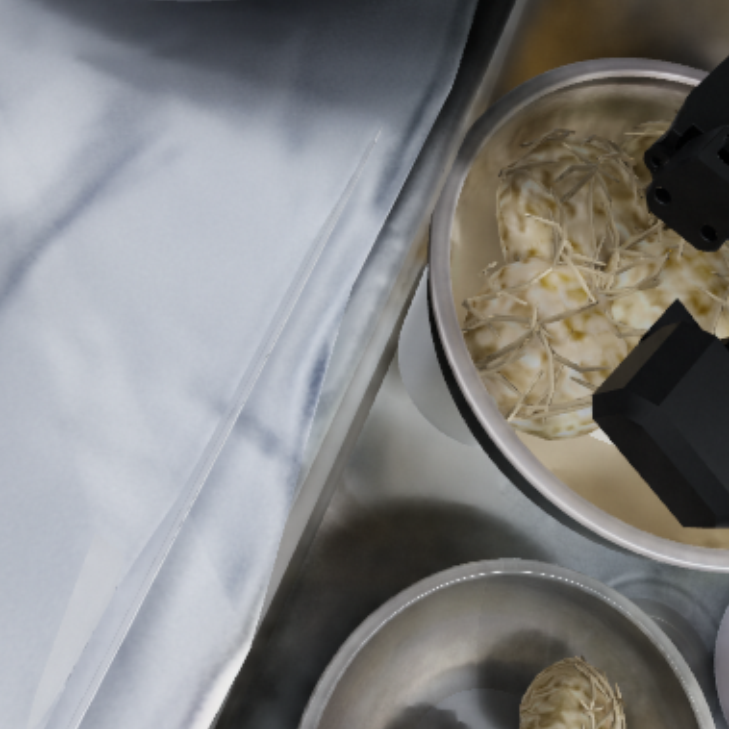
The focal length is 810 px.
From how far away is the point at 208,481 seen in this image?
0.696ft

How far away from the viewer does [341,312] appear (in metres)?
0.236

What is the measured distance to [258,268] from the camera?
23.6 cm

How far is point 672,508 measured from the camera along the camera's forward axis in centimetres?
25.8

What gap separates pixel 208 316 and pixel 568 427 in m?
0.154

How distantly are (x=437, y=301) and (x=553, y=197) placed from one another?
74 millimetres

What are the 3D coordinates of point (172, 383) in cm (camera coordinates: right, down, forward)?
(-4.8, 0.5, 22.0)

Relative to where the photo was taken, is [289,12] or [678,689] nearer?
[289,12]

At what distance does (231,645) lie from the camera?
0.200m

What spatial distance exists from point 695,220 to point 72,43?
0.187 metres

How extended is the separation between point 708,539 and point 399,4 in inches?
9.86

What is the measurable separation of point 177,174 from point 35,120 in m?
0.038

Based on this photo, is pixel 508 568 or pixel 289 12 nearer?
pixel 289 12

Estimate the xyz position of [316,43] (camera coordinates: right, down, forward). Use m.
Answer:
(-0.013, -0.099, 0.263)

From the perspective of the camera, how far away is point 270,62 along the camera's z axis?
0.258 m

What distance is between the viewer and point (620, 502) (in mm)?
358

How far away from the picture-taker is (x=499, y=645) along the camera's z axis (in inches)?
19.35

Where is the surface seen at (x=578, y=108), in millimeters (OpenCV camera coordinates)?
(105, -125, 392)

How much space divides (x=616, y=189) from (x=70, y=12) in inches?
8.43

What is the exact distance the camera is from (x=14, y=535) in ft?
0.664
